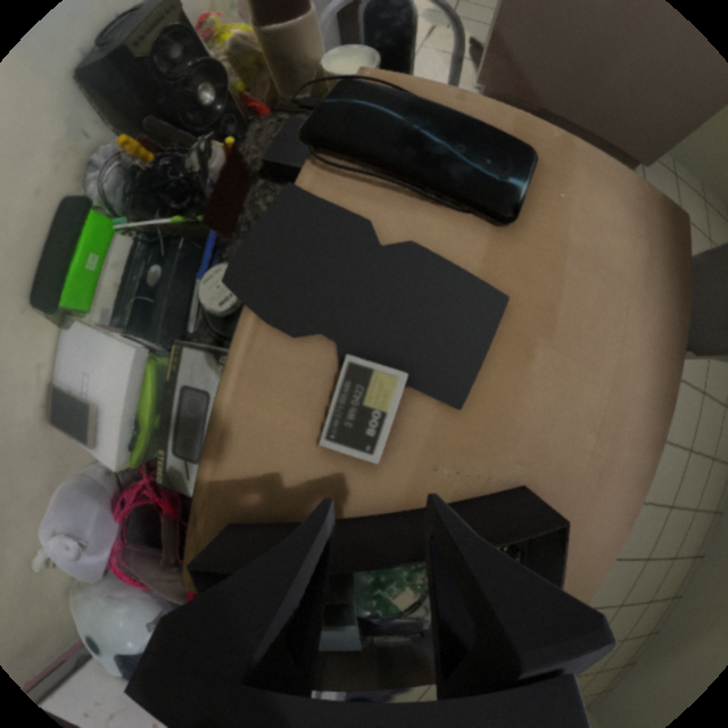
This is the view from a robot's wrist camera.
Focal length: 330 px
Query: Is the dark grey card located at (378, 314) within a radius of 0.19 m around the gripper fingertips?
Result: Yes.
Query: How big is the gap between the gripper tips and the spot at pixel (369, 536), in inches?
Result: 2.0 in.
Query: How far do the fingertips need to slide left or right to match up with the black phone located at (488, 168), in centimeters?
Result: Roughly 6.4 cm right for the black phone located at (488, 168).
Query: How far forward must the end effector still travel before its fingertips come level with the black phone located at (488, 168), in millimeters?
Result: Close to 111 mm.
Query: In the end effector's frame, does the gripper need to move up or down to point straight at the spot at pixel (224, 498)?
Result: In the gripper's frame, the vertical direction toward the spot at pixel (224, 498) is down.
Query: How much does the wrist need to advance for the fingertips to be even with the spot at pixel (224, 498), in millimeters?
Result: 49 mm along the approach axis.
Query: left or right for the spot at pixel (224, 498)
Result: From what I can see, left.
